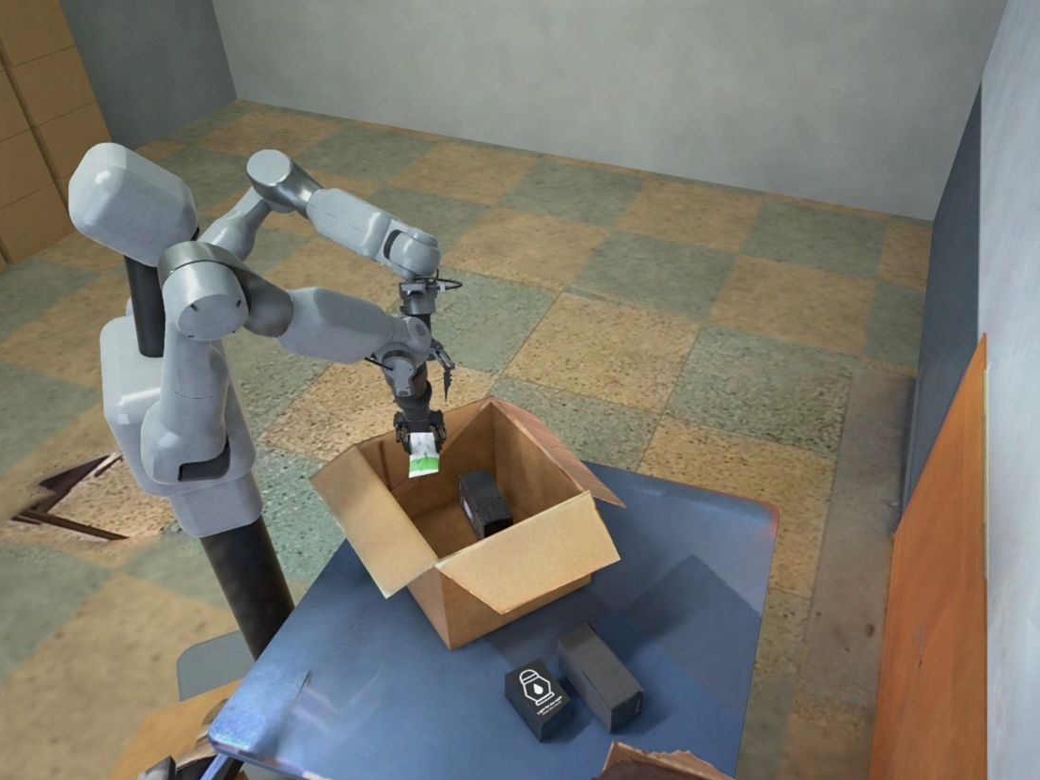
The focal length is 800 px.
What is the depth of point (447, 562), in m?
1.473
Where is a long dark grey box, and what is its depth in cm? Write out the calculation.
Pixel: (614, 684)
Endpoints: (567, 633), (632, 719)
Size in pixels = √((632 - 567)² + (719 - 633)²) = 108 px
Physical size ≈ 20.5 cm
Depth = focal length · physical size / size in pixels = 800 · 20.5 / 108 = 151.9 cm
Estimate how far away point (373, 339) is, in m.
1.238
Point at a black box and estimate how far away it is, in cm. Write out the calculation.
Pixel: (551, 700)
Endpoints: (516, 669), (560, 728)
Size in pixels = √((560 - 516)² + (728 - 669)²) = 74 px
Physical size ≈ 13.9 cm
Depth = focal length · physical size / size in pixels = 800 · 13.9 / 74 = 150.3 cm
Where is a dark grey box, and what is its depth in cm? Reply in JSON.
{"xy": [489, 515], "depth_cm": 180.0}
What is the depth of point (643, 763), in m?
1.031
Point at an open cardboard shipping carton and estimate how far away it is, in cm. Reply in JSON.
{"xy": [535, 557], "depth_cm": 151.3}
